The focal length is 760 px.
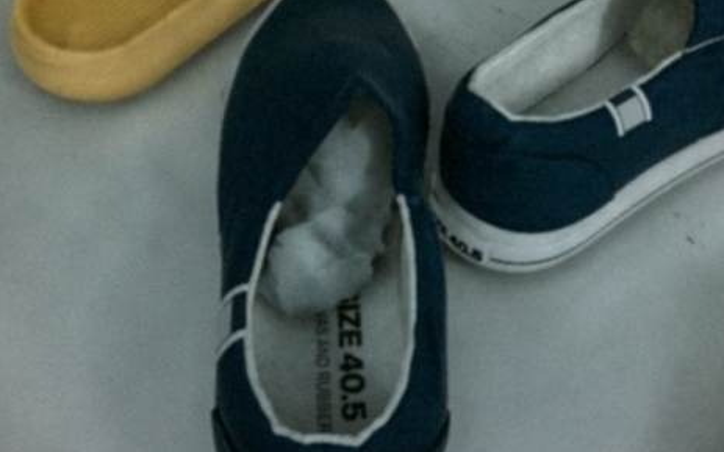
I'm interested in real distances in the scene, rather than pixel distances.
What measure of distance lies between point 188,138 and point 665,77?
0.207m

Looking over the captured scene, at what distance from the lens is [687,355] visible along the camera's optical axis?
276 millimetres

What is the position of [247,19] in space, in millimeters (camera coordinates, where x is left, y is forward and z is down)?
(61, 407, -110)

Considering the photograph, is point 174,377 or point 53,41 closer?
point 174,377

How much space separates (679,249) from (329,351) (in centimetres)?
14.9

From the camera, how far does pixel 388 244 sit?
28.7 cm

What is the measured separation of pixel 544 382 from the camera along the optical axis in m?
0.273

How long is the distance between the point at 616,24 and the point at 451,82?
0.080 metres

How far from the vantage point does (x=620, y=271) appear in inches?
11.81

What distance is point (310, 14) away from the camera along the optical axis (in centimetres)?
32.4

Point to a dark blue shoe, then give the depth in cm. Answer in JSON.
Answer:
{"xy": [315, 408], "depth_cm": 24.8}

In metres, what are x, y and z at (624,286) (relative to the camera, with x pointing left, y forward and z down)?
(-0.102, 0.295, 0.024)

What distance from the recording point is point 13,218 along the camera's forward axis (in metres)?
0.331

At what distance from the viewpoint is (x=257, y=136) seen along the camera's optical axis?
10.83 inches

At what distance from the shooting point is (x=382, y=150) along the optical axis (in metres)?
0.278

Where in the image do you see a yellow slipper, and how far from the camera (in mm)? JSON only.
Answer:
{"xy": [133, 3], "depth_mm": 389}
